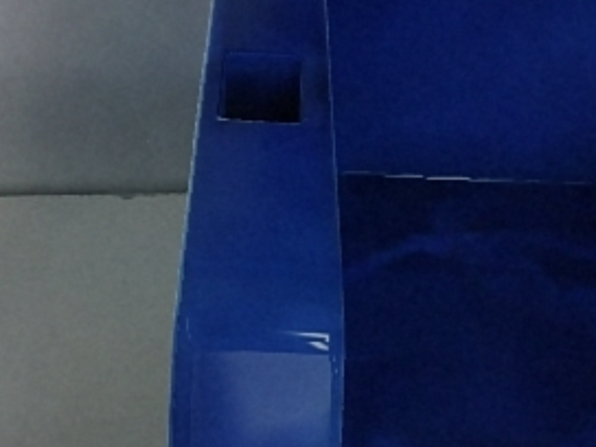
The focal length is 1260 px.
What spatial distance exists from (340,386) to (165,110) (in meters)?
0.400

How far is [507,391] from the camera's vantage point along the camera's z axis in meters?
0.243

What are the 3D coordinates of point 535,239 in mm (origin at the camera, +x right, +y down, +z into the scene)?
(54, 4, 285)

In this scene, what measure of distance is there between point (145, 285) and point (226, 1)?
0.332m

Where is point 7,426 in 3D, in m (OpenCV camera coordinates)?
(-0.089, 0.062, 0.386)

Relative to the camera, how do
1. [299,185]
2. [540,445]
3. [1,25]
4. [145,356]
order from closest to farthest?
[299,185]
[540,445]
[145,356]
[1,25]

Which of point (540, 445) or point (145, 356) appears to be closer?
point (540, 445)

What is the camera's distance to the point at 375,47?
0.283m

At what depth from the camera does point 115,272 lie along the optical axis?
0.452 meters

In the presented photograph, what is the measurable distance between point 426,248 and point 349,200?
0.024 m

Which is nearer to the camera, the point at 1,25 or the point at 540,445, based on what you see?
the point at 540,445

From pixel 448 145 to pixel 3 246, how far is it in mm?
218

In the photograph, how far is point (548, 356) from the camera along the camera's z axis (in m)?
0.252

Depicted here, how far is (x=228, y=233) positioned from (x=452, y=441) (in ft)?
0.492

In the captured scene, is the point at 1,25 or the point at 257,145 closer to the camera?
the point at 257,145

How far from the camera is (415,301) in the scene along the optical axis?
0.264 m

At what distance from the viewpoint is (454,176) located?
0.302 meters

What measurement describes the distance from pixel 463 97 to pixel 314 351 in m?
0.214

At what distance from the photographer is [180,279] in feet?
0.285

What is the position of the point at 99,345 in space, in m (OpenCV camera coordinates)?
(-0.066, 0.041, 0.420)

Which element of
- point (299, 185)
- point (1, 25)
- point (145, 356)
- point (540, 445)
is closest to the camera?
point (299, 185)

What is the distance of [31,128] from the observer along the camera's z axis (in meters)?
0.472

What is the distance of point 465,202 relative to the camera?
0.970ft
